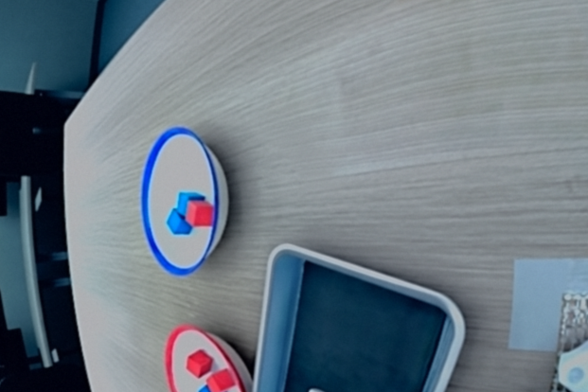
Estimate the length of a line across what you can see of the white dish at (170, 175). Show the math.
Actual size ~ 13.6 cm
Edges: (184, 127), (184, 275)
Size in pixels = 275 - 127 = 148 px
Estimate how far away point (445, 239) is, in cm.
17.3
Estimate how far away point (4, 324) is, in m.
0.297
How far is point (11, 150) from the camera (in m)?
1.316
